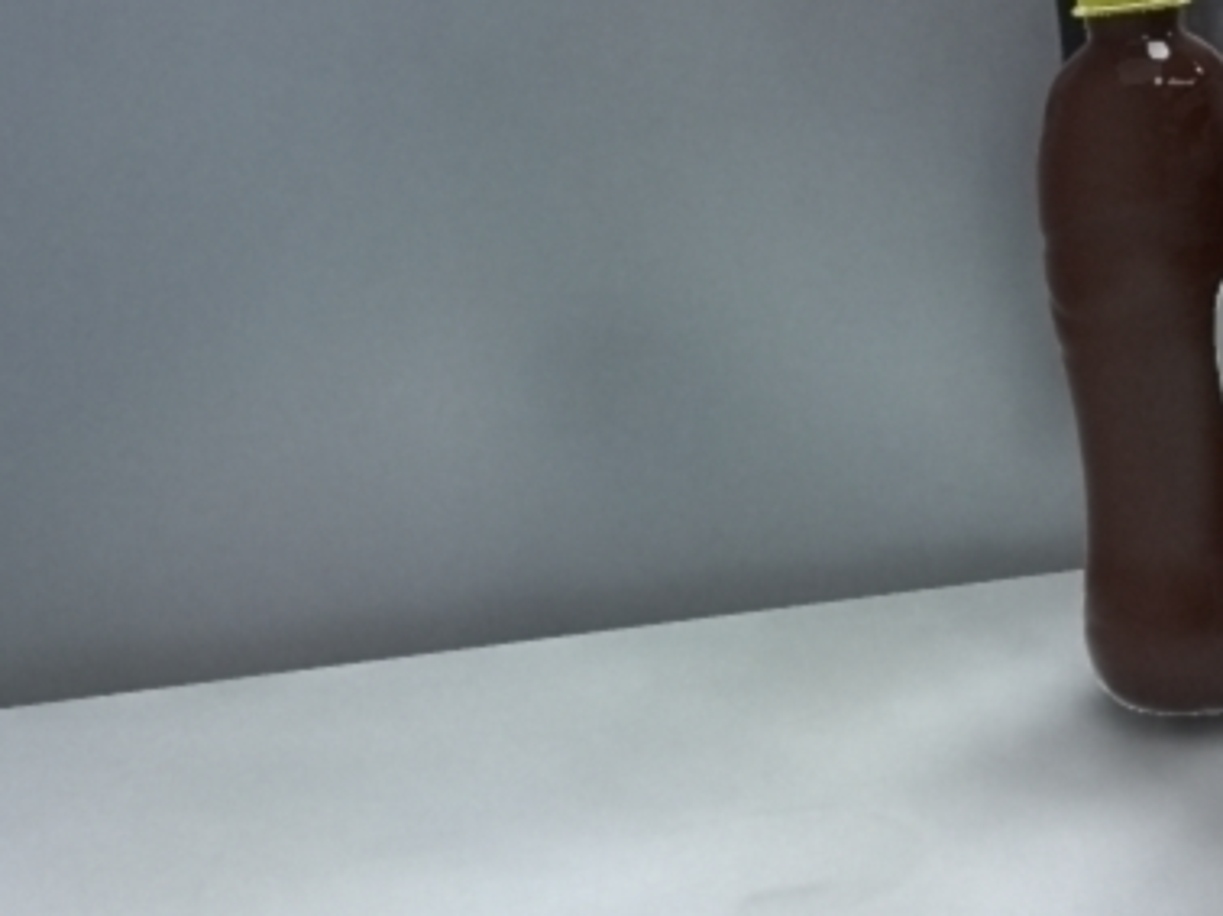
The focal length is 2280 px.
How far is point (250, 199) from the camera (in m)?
0.816
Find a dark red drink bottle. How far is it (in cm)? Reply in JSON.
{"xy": [1114, 234], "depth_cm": 62.3}
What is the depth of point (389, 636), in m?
0.860
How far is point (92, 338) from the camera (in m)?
0.832
